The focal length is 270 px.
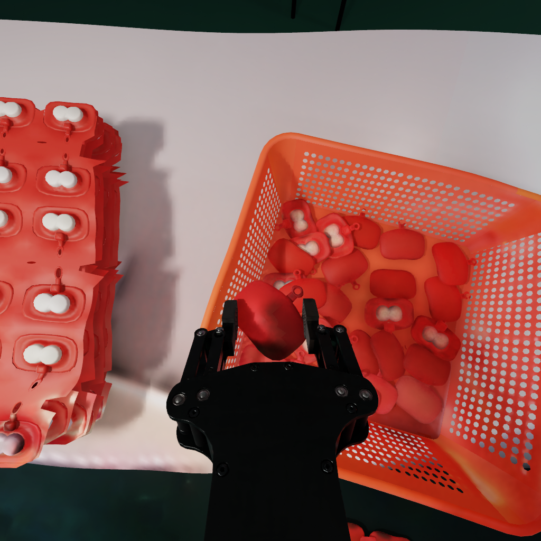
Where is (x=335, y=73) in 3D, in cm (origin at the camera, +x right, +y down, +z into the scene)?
(8.9, -27.0, 37.5)

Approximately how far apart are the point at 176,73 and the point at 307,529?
1.560 ft

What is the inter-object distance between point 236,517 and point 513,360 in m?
0.365

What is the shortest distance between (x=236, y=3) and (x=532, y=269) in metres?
1.768

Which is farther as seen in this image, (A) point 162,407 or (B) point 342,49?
(B) point 342,49

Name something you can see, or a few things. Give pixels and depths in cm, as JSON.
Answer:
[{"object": "orange basket", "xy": [519, 501], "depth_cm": 20.7}]

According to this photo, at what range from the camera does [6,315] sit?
0.743 feet

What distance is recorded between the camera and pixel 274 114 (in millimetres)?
364

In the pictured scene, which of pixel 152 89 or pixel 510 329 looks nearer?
pixel 510 329

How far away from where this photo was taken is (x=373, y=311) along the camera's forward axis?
1.021 ft

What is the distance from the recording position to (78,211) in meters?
0.251

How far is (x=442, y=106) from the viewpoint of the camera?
1.203 feet

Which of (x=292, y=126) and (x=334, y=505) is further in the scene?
(x=292, y=126)

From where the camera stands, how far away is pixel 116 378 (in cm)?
30.9

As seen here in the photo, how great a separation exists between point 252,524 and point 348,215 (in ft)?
1.022

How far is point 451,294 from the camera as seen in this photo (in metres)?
0.309

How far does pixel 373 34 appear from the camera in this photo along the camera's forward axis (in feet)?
1.265

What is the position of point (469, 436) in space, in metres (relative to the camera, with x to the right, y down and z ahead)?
(0.189, 0.158, 0.261)
